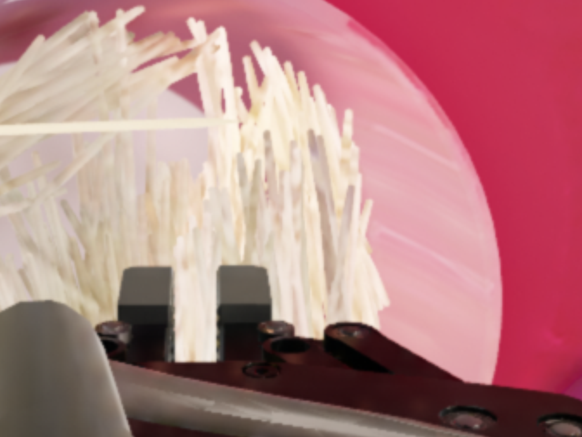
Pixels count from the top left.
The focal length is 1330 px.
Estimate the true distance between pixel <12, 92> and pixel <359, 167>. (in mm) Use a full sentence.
A straight line from pixel <12, 92> to pixel <359, 167> would be 74 mm long.
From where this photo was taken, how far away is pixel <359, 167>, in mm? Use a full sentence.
The range from the camera to pixel <359, 167> is 284 mm.
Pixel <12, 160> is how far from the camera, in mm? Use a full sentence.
Measured from the camera, pixel <12, 160> is 267 mm away.
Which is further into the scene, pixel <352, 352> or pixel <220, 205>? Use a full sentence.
Ranking pixel <352, 352> and pixel <220, 205> by depth, the farther comes out as pixel <220, 205>.
